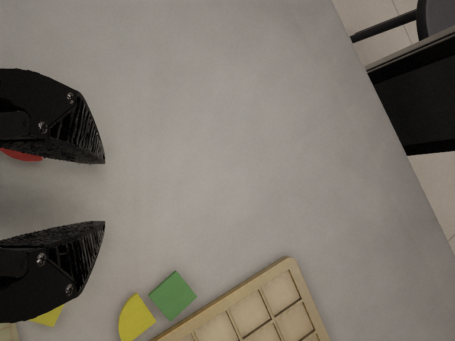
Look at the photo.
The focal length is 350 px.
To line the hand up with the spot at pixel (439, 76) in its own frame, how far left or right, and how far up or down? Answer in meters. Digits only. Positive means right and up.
[+0.314, +0.141]

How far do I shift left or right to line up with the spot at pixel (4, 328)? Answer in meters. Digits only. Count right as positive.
-0.060

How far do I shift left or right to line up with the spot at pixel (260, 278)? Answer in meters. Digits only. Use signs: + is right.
+0.093

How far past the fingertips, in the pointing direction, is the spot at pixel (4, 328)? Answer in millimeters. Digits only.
8

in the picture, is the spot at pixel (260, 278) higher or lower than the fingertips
Lower

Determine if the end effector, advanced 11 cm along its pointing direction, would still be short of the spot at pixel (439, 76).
Yes

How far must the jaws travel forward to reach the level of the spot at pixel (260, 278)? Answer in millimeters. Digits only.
75

